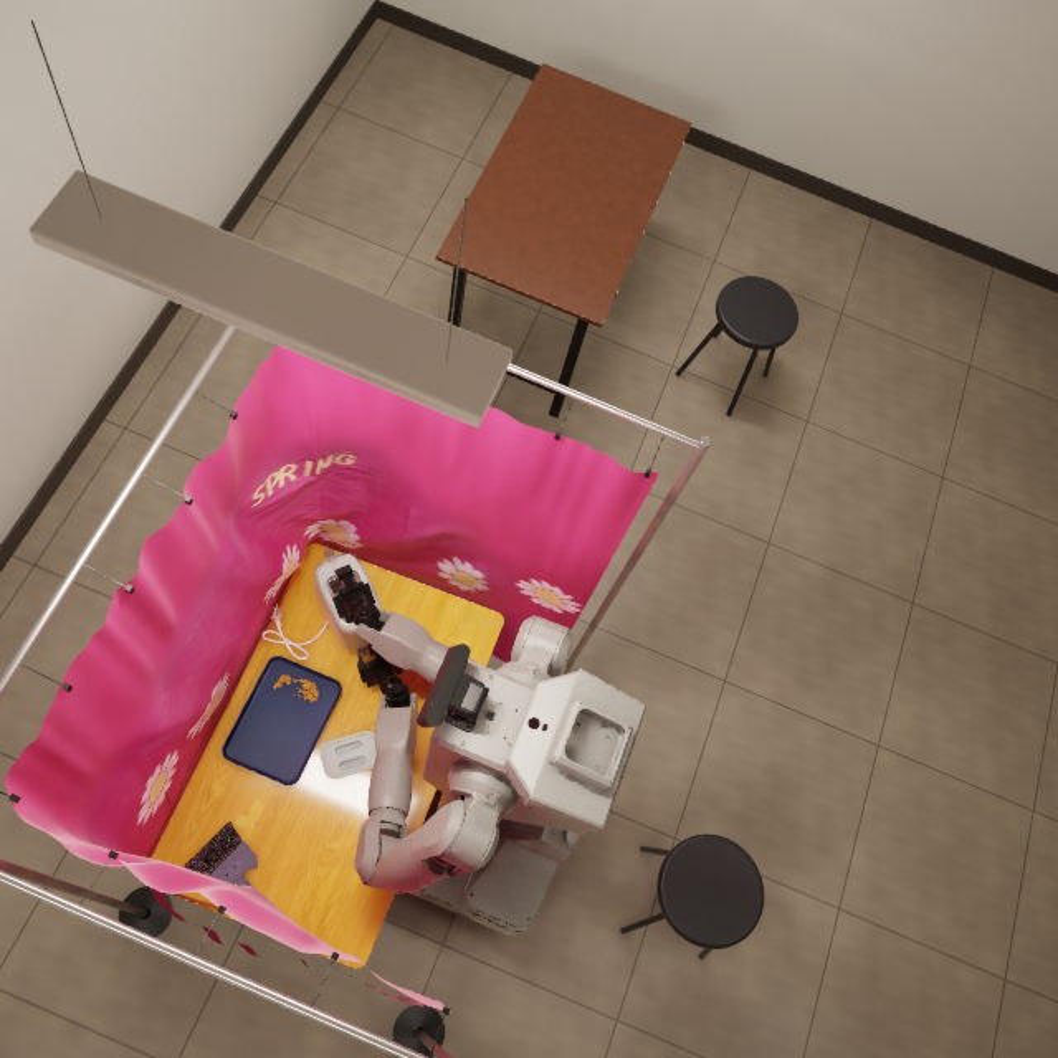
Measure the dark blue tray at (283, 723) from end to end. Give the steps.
True size ≈ 30.4 cm
Endpoints: (256, 772), (307, 668)
Apparent size = √((307 - 256)² + (772 - 668)²) = 116 px
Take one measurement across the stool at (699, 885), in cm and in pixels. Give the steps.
True size ≈ 30.6 cm
Endpoints: (686, 940), (712, 835)
Apparent size = √((712 - 686)² + (940 - 835)²) = 108 px
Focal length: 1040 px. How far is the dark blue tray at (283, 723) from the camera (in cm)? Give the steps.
Depth = focal length × true size / apparent size = 1040 × 30.4 / 116 = 272.6 cm
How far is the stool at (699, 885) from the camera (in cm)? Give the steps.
Depth = focal length × true size / apparent size = 1040 × 30.6 / 108 = 294.7 cm
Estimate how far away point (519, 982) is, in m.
3.290
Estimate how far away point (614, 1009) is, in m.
3.297
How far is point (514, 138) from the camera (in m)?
3.712
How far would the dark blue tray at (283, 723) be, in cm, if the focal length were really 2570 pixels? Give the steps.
Depth = focal length × true size / apparent size = 2570 × 30.4 / 116 = 673.5 cm
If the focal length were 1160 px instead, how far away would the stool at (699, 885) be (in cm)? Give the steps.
Depth = focal length × true size / apparent size = 1160 × 30.6 / 108 = 328.7 cm
